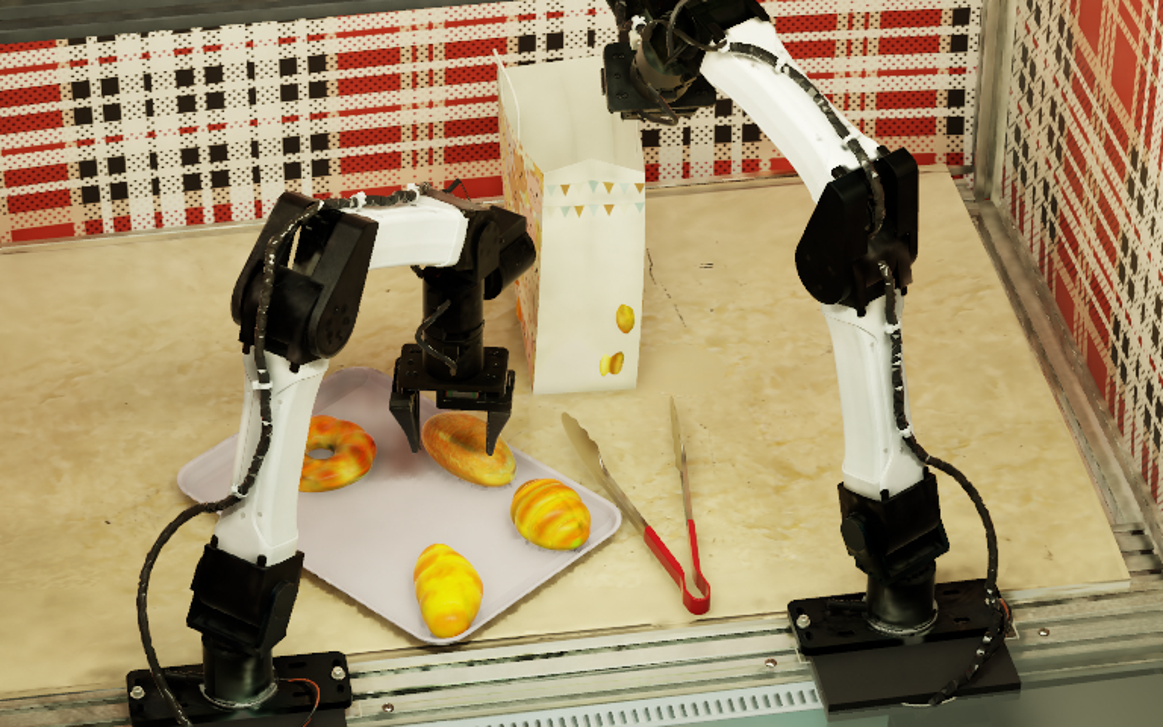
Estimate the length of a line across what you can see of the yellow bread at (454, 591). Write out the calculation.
Actual size ≈ 6.4 cm
Edge pixels: (414, 591), (483, 591)
Apparent size = 483 − 414 = 69 px
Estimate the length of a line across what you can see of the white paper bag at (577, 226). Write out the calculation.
Actual size ≈ 33.7 cm
Edge pixels: (565, 60), (589, 390)
Apparent size = √((589 − 565)² + (390 − 60)²) = 331 px
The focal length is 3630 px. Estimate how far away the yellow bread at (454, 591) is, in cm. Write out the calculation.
Depth = focal length × actual size ÷ apparent size = 3630 × 6.4 ÷ 69 = 336.7 cm
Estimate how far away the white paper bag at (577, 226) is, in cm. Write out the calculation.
Depth = focal length × actual size ÷ apparent size = 3630 × 33.7 ÷ 331 = 369.6 cm
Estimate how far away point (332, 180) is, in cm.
396.0
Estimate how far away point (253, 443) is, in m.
3.157
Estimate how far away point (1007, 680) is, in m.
3.301
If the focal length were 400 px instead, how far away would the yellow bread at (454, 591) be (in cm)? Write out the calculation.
Depth = focal length × actual size ÷ apparent size = 400 × 6.4 ÷ 69 = 37.1 cm
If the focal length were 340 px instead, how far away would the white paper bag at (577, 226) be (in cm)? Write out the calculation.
Depth = focal length × actual size ÷ apparent size = 340 × 33.7 ÷ 331 = 34.6 cm
